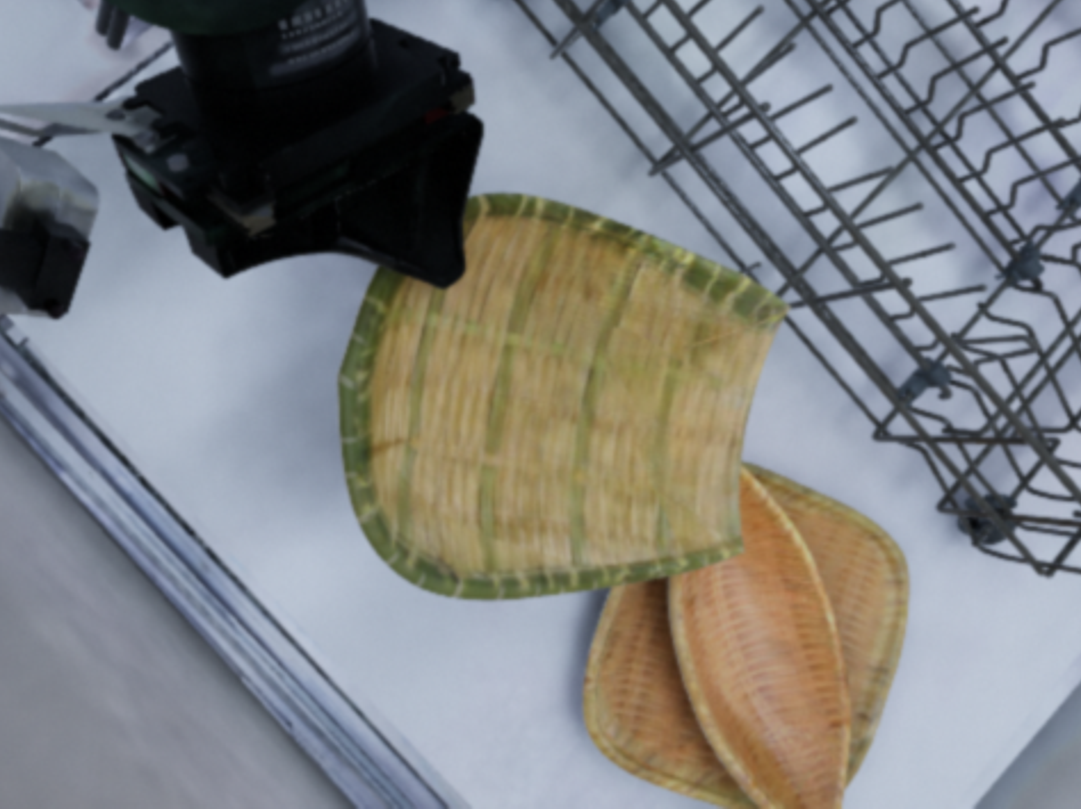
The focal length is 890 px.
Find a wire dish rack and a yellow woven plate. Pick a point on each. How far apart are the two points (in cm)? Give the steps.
Wire dish rack: pixel (981, 527), depth ≈ 59.8 cm
Yellow woven plate: pixel (591, 379), depth ≈ 42.0 cm
Offset across the image ≈ 30.4 cm
Depth offset = 59.8 − 42.0 = 17.8 cm
Distance = √(offset across the image² + depth offset²) = √(30.4² + 17.8²) = 35.2 cm
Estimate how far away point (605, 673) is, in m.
0.535
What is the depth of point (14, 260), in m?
0.229
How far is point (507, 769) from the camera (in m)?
0.544
